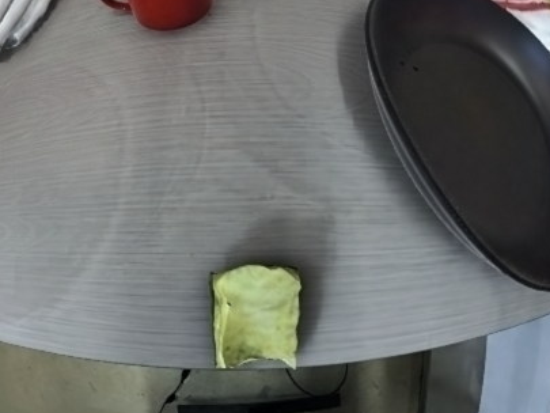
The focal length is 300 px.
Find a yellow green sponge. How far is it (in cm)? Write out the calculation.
Position in the image: (245, 314)
Edge pixels: (254, 264), (254, 361)
Size in the image = 361 - 264 = 97 px
Actual size ≈ 6.0 cm
Depth = focal length × actual size / size in the image = 300 × 6.0 / 97 = 18.6 cm
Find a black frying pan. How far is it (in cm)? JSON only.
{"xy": [473, 101], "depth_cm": 21.6}
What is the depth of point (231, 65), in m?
0.225
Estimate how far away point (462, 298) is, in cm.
19.3
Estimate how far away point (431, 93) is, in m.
0.216
